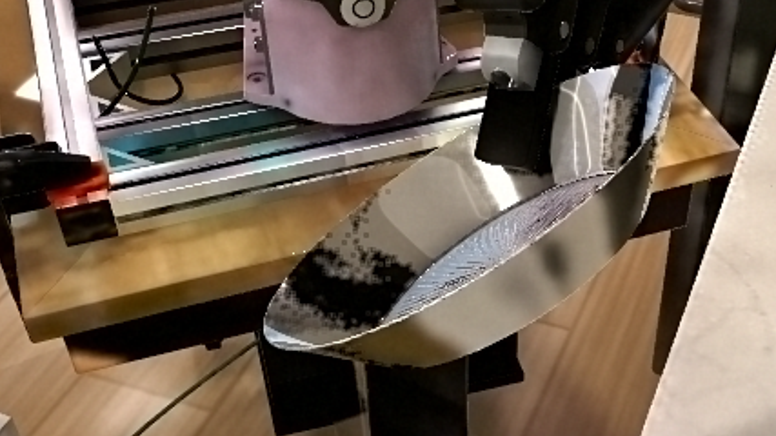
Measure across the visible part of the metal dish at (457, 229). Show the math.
Actual span ≈ 11.8 cm
Edges: (309, 352), (668, 112)
Span in the image = sqrt((668 - 309)^2 + (352 - 112)^2) = 432 px
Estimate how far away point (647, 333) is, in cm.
187.1
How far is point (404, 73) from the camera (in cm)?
93.7
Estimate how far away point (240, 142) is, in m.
0.980
